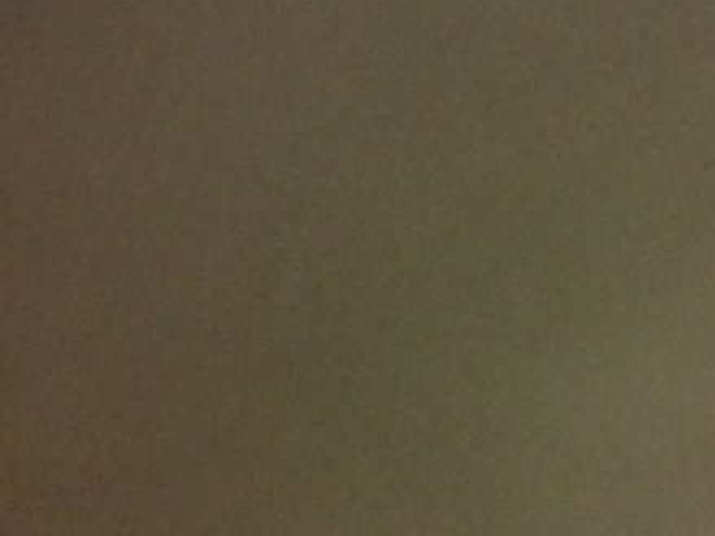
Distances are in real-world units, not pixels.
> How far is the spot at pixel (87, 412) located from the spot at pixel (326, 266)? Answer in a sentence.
A straight line from the spot at pixel (87, 412) to the spot at pixel (326, 266) would be 199 mm long.
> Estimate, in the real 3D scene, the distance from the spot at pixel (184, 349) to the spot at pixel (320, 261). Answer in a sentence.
distance from the spot at pixel (184, 349) to the spot at pixel (320, 261) is roughly 112 mm
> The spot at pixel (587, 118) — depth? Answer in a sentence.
The distance between the lens and the spot at pixel (587, 118) is 845 mm.
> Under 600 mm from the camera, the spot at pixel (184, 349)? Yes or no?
no
